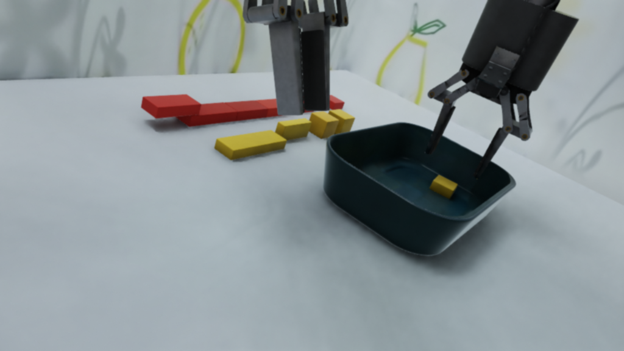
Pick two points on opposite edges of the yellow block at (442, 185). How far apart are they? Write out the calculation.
Real size ≈ 2.9 cm
Edges: (432, 181), (453, 191)
Size in pixels = √((453 - 432)² + (191 - 181)²) = 23 px
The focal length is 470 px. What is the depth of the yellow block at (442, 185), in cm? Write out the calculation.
Distance = focal length · real size / size in pixels = 470 · 2.9 / 23 = 59.3 cm
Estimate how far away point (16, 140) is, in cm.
39.8
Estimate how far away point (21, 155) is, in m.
0.382
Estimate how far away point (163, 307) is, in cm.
29.1
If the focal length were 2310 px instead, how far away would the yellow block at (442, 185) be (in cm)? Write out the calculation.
Distance = focal length · real size / size in pixels = 2310 · 2.9 / 23 = 291.3 cm
